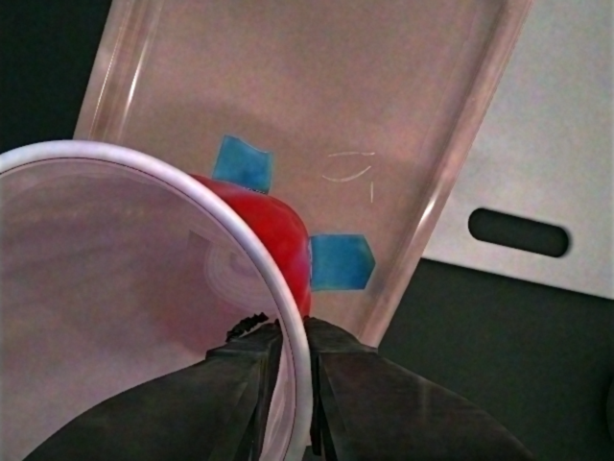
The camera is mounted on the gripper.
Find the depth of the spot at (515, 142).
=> Estimated at 341 mm.
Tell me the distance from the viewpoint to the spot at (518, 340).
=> Looks like 348 mm.
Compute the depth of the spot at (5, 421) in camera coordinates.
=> I'd say 128 mm.
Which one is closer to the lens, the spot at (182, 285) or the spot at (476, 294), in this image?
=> That's the spot at (182, 285).
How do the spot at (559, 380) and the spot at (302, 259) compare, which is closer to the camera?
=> Looks like the spot at (302, 259).
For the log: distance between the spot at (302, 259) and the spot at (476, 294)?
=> That's roughly 225 mm.
